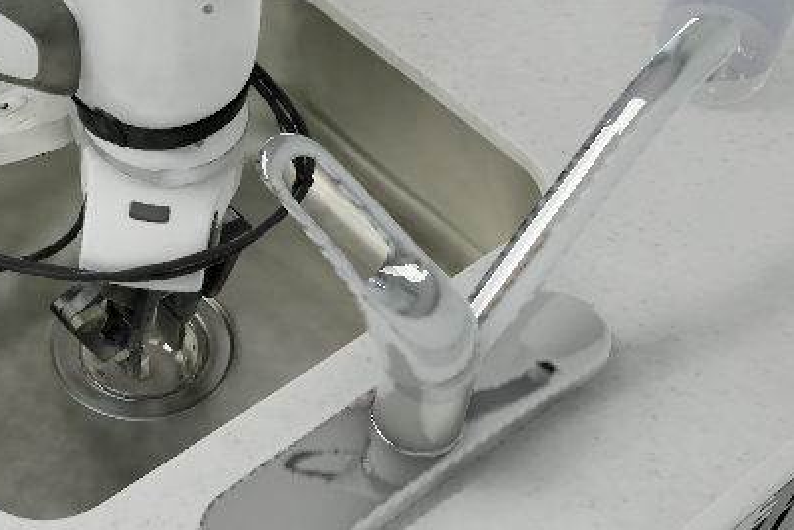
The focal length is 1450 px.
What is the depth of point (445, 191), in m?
0.94
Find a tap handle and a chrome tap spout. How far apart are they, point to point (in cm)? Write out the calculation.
Tap handle: pixel (419, 298), depth ≈ 63.7 cm
Chrome tap spout: pixel (624, 149), depth ≈ 67.4 cm
Offset in the image plane ≈ 12.3 cm
Depth offset = 67.4 - 63.7 = 3.7 cm
Distance = √(offset in the image plane² + depth offset²) = √(12.3² + 3.7²) = 12.8 cm
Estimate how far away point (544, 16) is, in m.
0.92
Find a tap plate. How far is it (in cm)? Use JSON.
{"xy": [542, 354], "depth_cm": 73.3}
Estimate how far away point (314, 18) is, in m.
0.96
